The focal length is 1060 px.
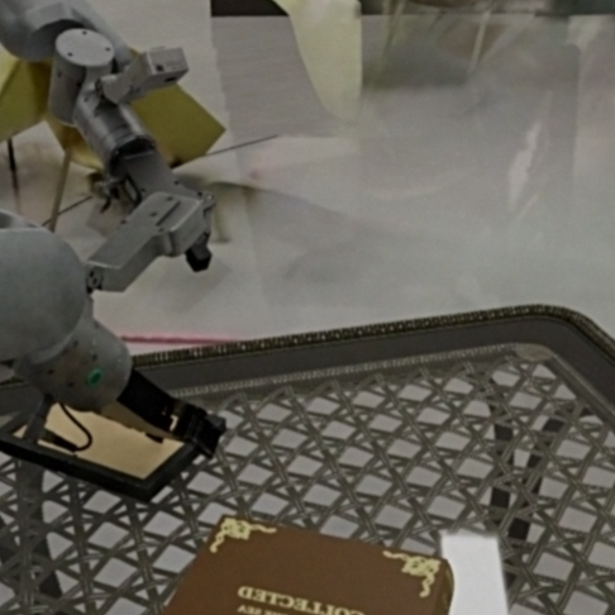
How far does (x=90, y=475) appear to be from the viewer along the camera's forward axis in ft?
2.602

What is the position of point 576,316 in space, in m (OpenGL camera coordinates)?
(0.262, -0.009, -1.049)

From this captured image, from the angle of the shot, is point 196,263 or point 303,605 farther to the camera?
point 196,263

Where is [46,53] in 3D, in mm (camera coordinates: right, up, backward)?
(-275, 267, -1097)

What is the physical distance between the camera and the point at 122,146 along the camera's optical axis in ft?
3.262

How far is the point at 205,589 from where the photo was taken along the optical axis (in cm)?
62.4

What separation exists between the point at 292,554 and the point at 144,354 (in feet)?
1.194

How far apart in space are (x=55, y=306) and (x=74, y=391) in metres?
0.110

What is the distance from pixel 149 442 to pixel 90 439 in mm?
143

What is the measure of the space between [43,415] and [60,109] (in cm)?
50.7

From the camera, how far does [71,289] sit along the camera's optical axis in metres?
0.556

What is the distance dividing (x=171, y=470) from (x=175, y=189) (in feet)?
0.995

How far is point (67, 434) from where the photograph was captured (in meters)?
0.845

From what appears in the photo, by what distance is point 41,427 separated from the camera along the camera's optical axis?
64.2 cm

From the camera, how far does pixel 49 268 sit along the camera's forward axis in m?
0.545

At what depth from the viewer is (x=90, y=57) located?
102.8 cm

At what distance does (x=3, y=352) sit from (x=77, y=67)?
0.558 metres

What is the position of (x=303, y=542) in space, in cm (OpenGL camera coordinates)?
(-0.3, -14.8, -66.5)

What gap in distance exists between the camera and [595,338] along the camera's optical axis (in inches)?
39.91
